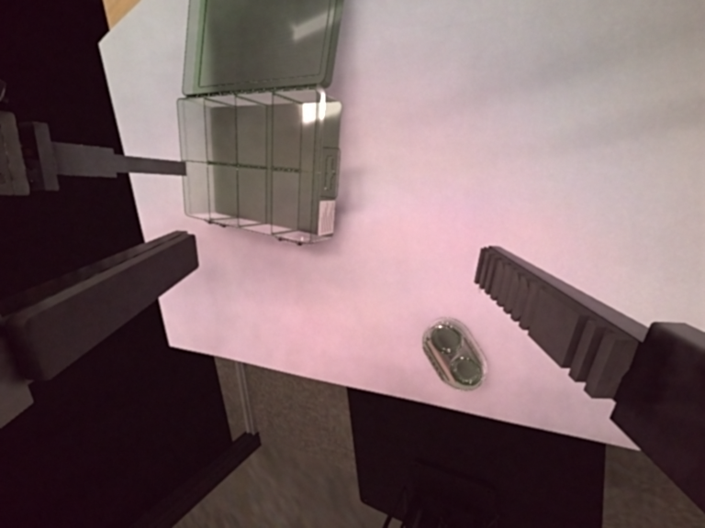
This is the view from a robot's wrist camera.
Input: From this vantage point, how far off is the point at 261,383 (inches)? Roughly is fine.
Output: 58 inches
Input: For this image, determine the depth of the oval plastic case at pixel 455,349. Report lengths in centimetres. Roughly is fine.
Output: 24 centimetres
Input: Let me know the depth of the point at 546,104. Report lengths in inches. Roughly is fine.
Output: 8 inches
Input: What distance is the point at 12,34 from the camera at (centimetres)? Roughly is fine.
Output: 92 centimetres
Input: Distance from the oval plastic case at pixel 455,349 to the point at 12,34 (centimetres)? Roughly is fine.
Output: 151 centimetres
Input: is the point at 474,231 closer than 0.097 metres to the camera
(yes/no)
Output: No
